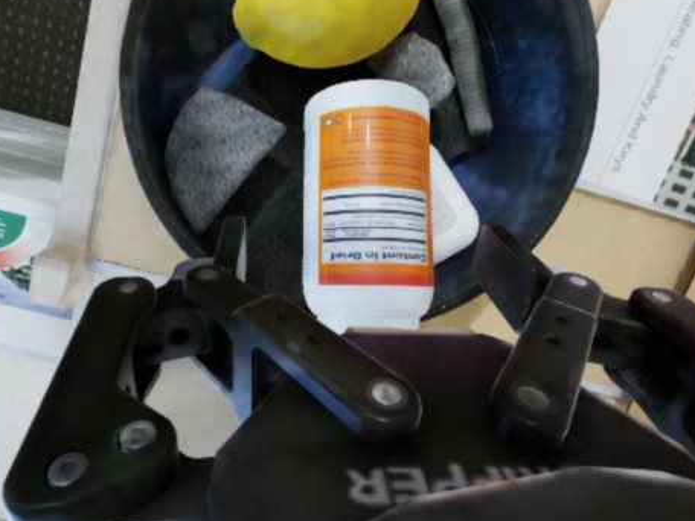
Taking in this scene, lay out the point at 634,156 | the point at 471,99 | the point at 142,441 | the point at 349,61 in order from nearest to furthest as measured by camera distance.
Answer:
the point at 142,441, the point at 349,61, the point at 471,99, the point at 634,156

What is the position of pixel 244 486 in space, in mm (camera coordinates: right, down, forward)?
(-16, 33, 67)

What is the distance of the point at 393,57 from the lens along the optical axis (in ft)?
0.581

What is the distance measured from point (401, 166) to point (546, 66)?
92 mm

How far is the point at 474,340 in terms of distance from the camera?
104 mm

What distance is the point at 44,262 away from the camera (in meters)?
0.211

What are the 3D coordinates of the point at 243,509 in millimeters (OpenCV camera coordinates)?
(-15, 35, 64)

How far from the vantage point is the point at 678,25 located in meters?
0.235

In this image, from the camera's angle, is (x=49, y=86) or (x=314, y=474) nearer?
(x=314, y=474)

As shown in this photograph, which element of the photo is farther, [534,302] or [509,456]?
[534,302]

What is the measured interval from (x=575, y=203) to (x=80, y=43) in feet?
2.995

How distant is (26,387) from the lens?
0.305 m

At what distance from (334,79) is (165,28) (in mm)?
76

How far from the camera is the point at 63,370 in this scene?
77 mm

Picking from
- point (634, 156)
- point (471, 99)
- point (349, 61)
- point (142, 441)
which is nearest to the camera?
point (142, 441)

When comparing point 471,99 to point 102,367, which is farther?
point 471,99

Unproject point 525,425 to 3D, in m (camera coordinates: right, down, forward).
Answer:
(0.027, 0.026, 0.076)

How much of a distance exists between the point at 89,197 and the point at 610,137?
0.282 m

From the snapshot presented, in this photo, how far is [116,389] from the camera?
75 millimetres

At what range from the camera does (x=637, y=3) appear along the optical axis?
0.228m

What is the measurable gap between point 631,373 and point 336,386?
0.095 m

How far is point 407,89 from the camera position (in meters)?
0.155

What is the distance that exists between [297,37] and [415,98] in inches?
1.92
